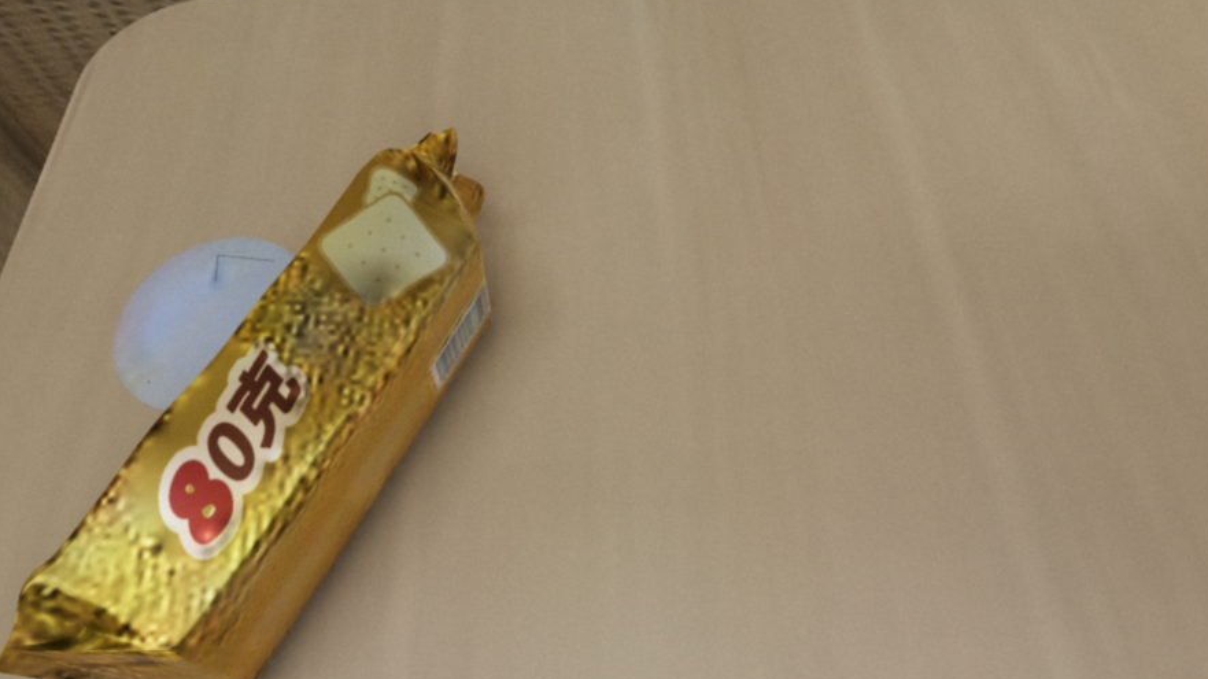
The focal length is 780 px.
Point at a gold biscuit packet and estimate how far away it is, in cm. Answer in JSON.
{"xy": [125, 613], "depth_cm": 18.8}
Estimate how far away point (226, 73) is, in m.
0.366
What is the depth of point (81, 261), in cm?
32.0
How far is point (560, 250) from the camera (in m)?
0.293
